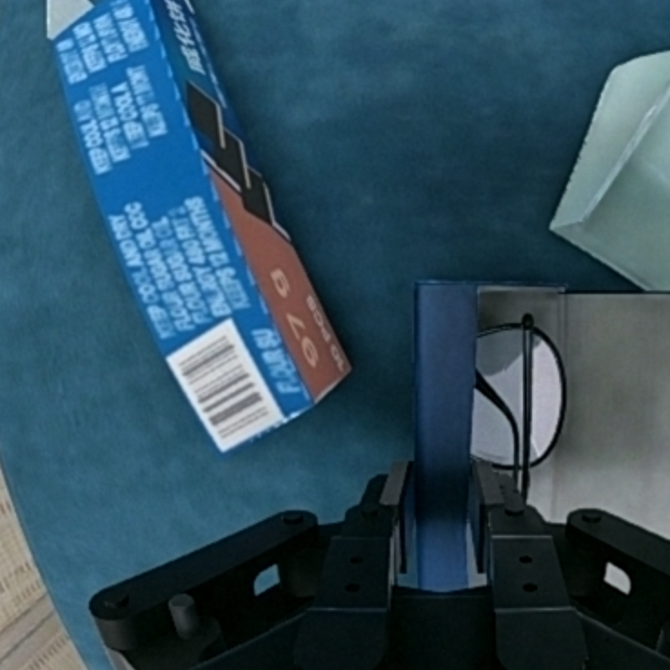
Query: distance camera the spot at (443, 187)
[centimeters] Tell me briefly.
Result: In this image, the depth of the spot at (443, 187) is roughly 18.5cm.
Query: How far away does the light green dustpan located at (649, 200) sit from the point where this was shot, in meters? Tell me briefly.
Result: The light green dustpan located at (649, 200) is at a depth of 0.164m.
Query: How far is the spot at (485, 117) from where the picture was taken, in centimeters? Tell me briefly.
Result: In this image, the depth of the spot at (485, 117) is roughly 17.8cm.
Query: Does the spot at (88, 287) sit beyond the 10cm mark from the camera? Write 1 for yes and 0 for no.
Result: 1
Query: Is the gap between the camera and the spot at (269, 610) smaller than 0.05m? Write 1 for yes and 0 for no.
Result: 0
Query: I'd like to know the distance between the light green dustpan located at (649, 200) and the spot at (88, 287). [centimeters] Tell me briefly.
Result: From the light green dustpan located at (649, 200) to the spot at (88, 287) it is 27.8cm.
